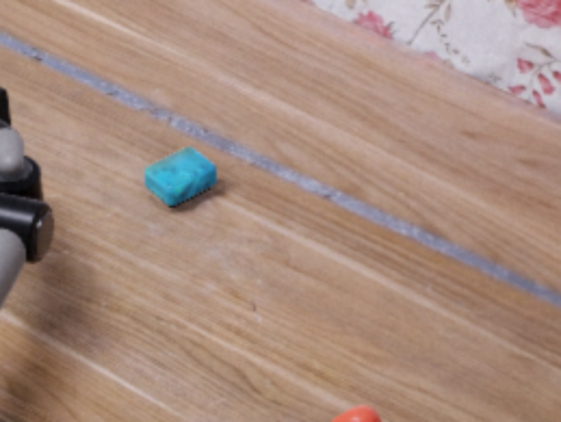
Estimate the distance that separates the small turquoise block at pixel [172, 176] and point [538, 126]. Give it in feet.
1.4ft

I'd like the distance from the camera to point [434, 355]. Give it in feet.
9.0ft

How much distance lies between point [471, 27] and point [399, 394], point to point, in feet?
1.8ft

